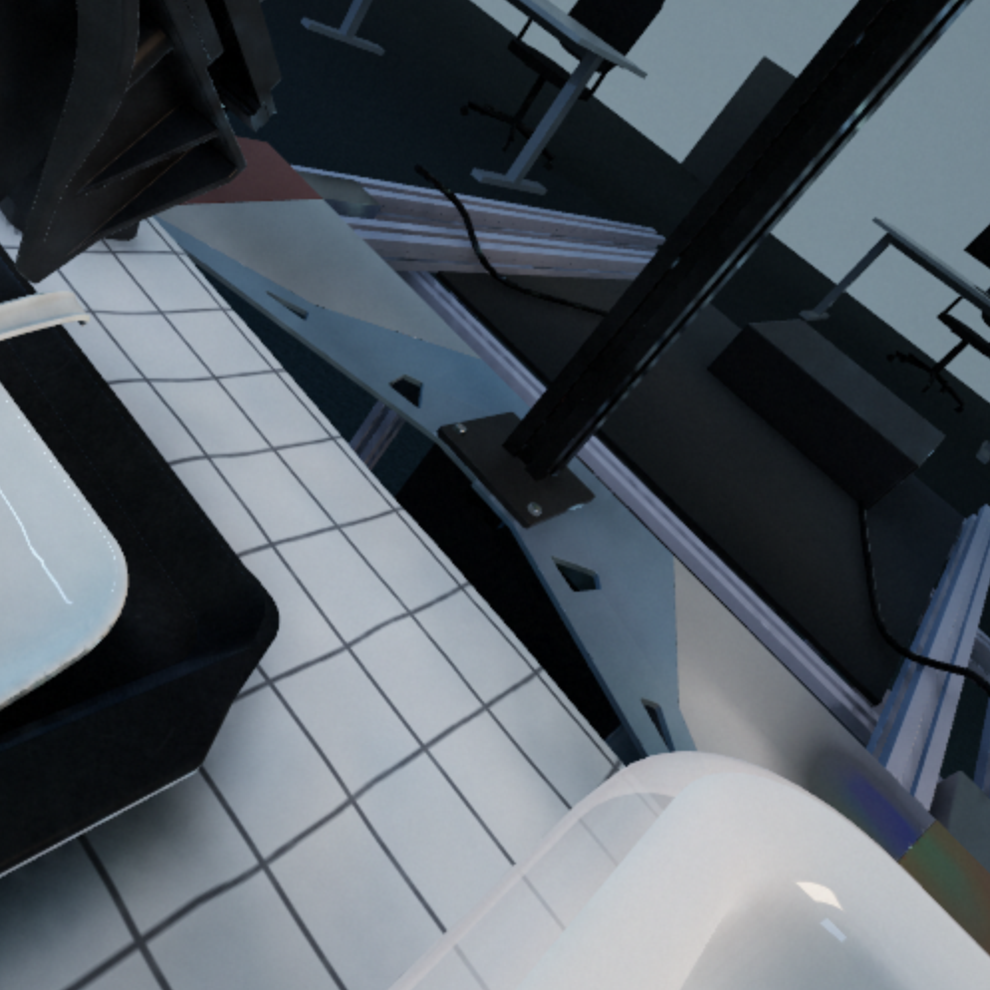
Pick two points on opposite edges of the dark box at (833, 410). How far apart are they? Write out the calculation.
True size ≈ 22.9 cm
Edge pixels: (741, 329), (908, 475)
Size in the image = √((908 − 741)² + (475 − 329)²) = 222 px
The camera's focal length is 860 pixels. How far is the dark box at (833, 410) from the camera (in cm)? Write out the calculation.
Distance = focal length × true size / size in the image = 860 × 22.9 / 222 = 88.7 cm
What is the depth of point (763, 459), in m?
0.88
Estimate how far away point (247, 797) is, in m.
0.25
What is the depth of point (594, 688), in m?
0.88
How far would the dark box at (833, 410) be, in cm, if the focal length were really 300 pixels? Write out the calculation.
Distance = focal length × true size / size in the image = 300 × 22.9 / 222 = 30.9 cm
